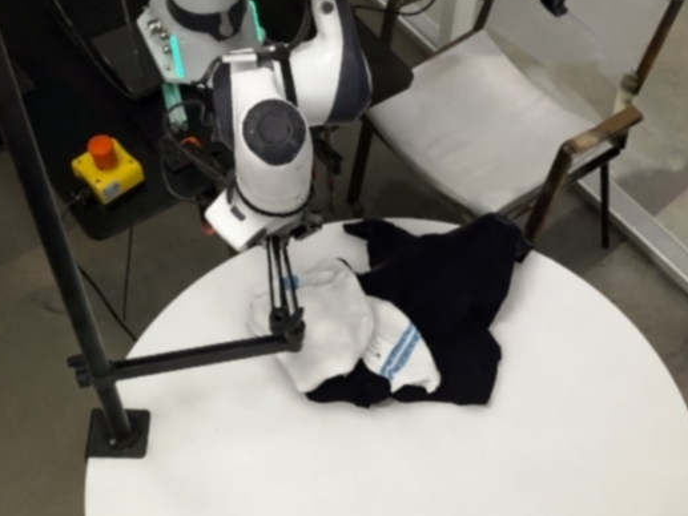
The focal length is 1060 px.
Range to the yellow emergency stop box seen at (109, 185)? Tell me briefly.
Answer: Estimated at 1.56 meters.
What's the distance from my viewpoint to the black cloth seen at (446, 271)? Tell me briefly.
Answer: Somewhere near 1.63 meters.
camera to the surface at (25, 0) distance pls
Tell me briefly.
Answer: Around 1.87 meters.
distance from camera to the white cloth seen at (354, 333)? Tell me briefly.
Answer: 1.57 meters from the camera.
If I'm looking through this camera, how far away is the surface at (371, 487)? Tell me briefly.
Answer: Depth: 1.50 meters.
